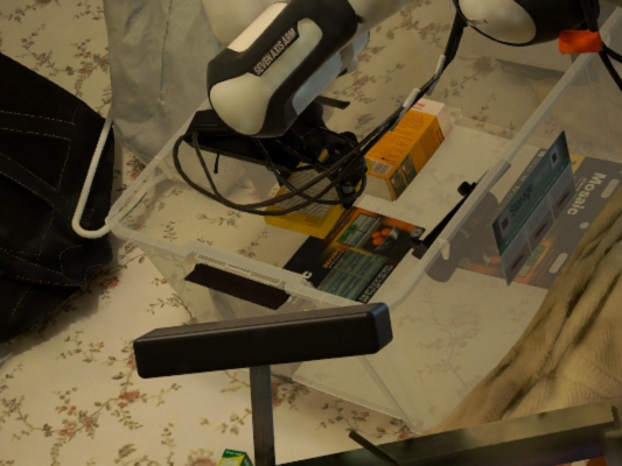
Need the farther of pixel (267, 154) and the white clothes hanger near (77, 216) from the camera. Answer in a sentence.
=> The white clothes hanger near (77, 216), it's more distant.
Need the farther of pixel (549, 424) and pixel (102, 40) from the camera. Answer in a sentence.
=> Pixel (102, 40), it's more distant.
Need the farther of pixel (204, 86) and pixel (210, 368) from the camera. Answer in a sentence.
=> Pixel (204, 86), it's more distant.
